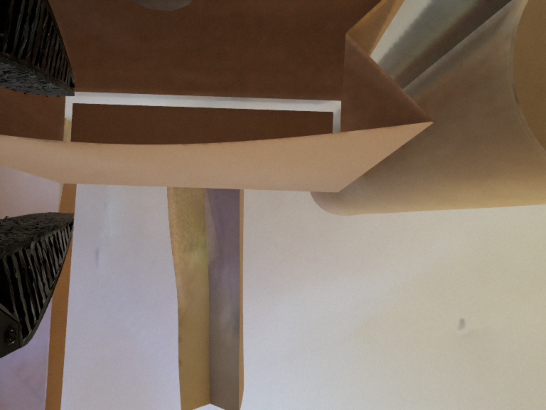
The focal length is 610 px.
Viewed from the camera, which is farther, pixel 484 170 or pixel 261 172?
pixel 261 172

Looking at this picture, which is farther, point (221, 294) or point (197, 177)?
point (221, 294)

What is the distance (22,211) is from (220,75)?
29.7 centimetres

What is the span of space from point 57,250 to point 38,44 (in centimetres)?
5.7

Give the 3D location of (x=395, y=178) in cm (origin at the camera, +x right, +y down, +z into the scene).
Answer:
(7.5, -1.6, 37.2)

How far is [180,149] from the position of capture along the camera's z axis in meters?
0.211

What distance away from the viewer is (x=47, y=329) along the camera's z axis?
589mm

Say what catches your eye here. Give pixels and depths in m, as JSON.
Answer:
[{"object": "standing brown paper bag", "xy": [216, 262], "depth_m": 0.576}]

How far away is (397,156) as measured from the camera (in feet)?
1.135

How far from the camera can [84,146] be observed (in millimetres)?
207

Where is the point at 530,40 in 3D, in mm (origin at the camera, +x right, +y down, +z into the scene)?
(82, -53, 194)

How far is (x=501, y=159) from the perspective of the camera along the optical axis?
0.225m

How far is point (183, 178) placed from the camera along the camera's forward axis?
355 mm

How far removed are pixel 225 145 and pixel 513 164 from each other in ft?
0.342

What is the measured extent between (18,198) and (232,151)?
0.432m

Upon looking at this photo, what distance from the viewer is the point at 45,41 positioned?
0.160 metres

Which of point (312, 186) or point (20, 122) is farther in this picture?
point (312, 186)

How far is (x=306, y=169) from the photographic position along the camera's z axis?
1.001ft
